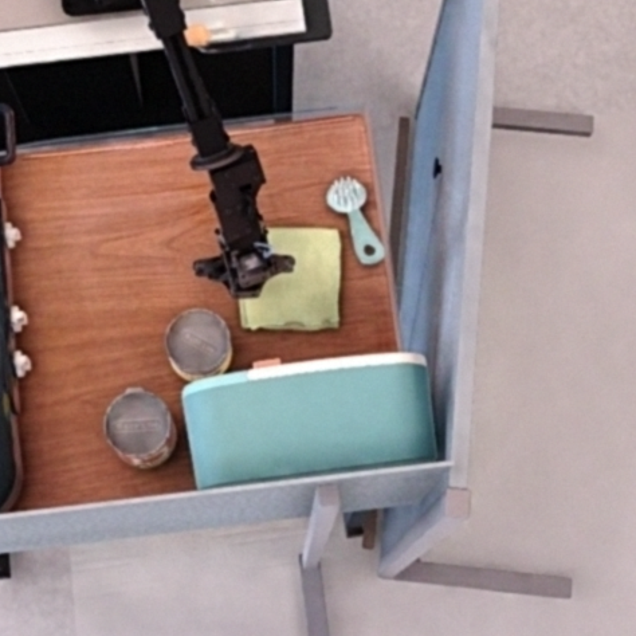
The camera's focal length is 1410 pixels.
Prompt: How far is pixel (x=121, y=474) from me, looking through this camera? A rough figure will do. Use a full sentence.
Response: The camera sees pixel (x=121, y=474) at a depth of 1.4 m.

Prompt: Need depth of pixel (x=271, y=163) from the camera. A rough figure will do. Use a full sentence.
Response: The camera is separated from pixel (x=271, y=163) by 1.5 m.

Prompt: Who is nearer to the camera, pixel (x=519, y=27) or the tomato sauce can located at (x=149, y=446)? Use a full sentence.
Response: Pixel (x=519, y=27) and the tomato sauce can located at (x=149, y=446) differ in depth, and the closer of them is the tomato sauce can located at (x=149, y=446).

